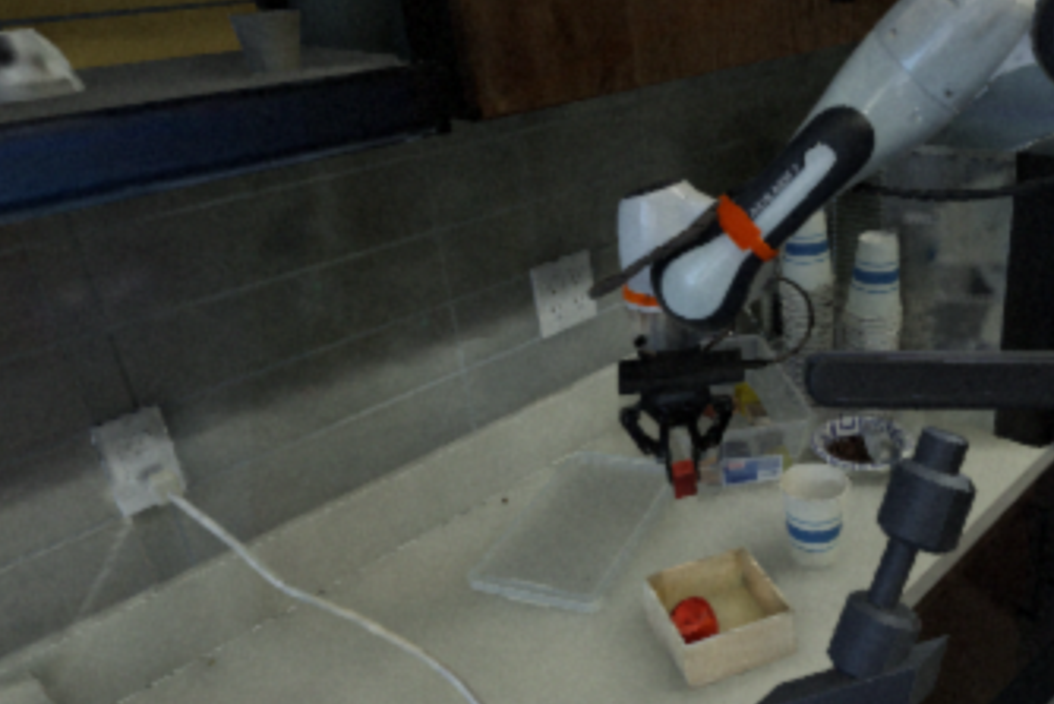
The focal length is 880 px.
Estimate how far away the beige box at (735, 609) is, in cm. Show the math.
True size ≈ 14.7 cm
Opposite edges: (659, 637), (782, 593)
Size in pixels = √((782 − 659)² + (637 − 593)²) = 131 px
Depth = focal length × true size / size in pixels = 880 × 14.7 / 131 = 98.7 cm
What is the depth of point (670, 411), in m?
1.018
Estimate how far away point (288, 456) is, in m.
1.110
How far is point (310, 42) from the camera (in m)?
0.970
